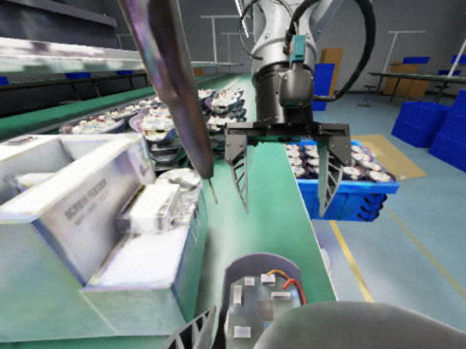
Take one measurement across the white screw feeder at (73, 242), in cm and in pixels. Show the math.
Actual size ≈ 19.2 cm
Edges: (72, 134), (75, 338)
Apparent size = √((75 - 72)² + (338 - 134)²) = 204 px
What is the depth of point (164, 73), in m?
0.138
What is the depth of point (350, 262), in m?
1.051
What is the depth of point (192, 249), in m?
0.176
